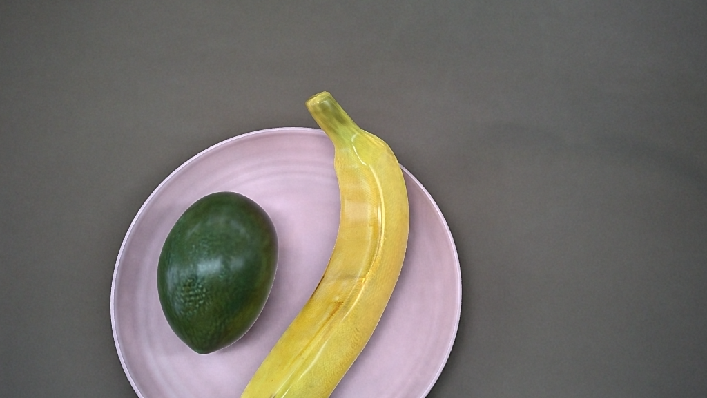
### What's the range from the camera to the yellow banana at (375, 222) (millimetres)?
385 millimeters

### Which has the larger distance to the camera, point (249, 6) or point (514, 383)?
point (249, 6)

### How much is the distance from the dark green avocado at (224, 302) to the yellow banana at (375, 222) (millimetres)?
93 millimeters

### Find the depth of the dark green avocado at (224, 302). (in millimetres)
356 millimeters

